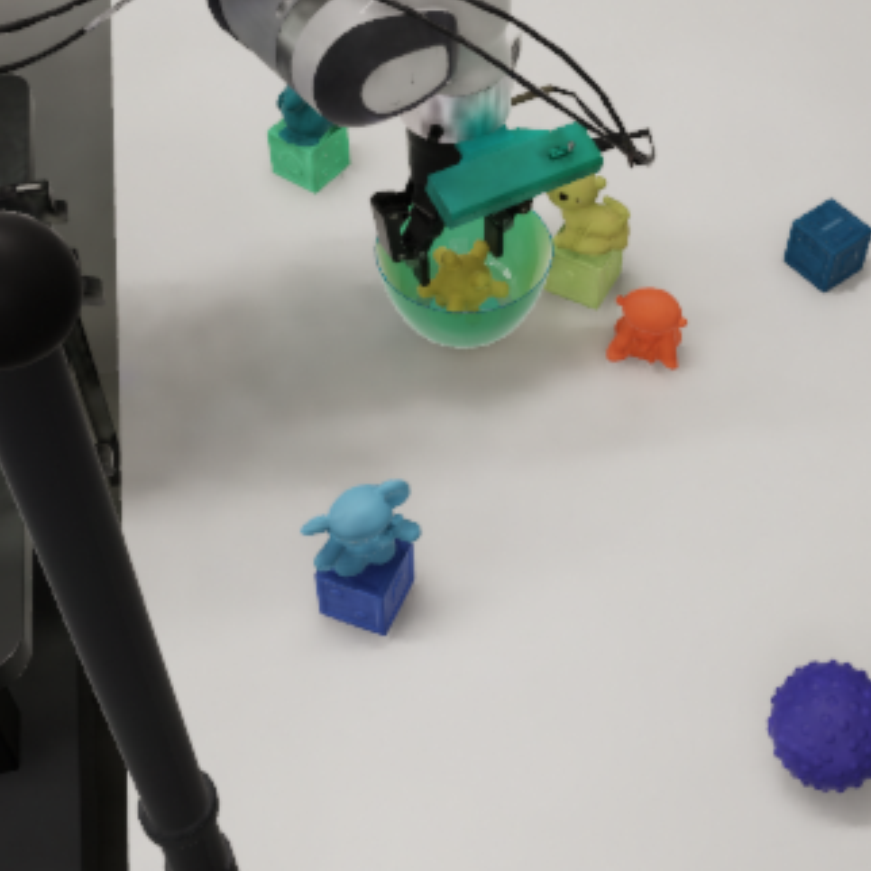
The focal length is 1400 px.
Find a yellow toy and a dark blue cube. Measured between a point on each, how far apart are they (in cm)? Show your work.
Yellow toy: pixel (607, 231), depth ~ 121.9 cm
Dark blue cube: pixel (837, 244), depth ~ 126.9 cm
Offset across the image ~ 20.8 cm
Depth offset = 126.9 - 121.9 = 5.0 cm
Distance = sqrt(offset across the image**2 + depth offset**2) = sqrt(20.8**2 + 5.0**2) = 21.4 cm
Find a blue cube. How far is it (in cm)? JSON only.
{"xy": [390, 585], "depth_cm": 99.8}
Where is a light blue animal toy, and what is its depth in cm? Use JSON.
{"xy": [377, 531], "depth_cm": 94.7}
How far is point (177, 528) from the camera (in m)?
1.07
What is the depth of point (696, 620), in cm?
105.5
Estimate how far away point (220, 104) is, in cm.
141.4
